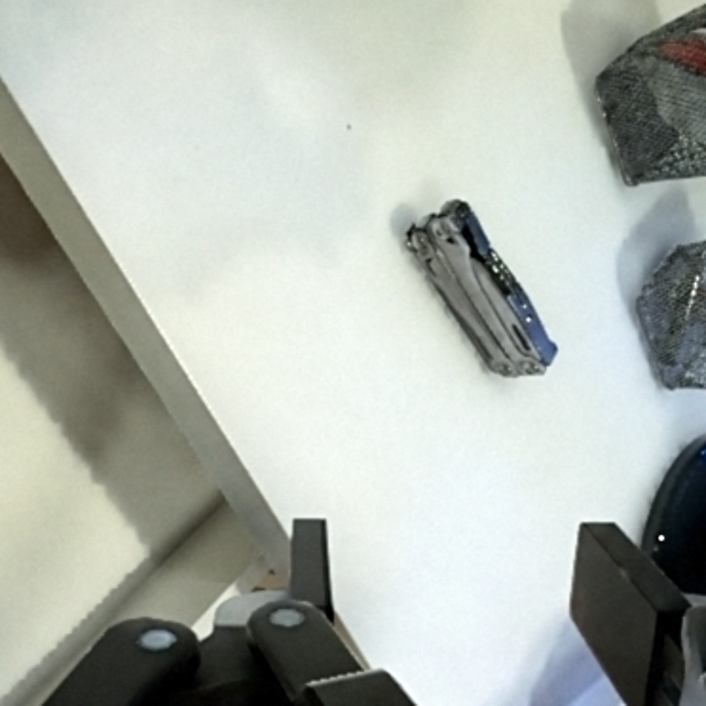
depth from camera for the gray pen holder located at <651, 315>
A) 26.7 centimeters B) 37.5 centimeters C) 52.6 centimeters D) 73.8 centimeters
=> C)
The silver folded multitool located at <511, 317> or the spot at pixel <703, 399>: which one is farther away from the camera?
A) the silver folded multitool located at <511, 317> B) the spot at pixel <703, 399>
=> B)
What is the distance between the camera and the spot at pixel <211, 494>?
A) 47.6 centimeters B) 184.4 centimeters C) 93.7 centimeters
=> A)
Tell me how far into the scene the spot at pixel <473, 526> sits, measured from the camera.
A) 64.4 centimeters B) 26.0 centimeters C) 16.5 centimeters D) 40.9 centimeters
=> D)
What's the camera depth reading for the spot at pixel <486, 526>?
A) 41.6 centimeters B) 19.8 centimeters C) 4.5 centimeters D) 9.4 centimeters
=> A)
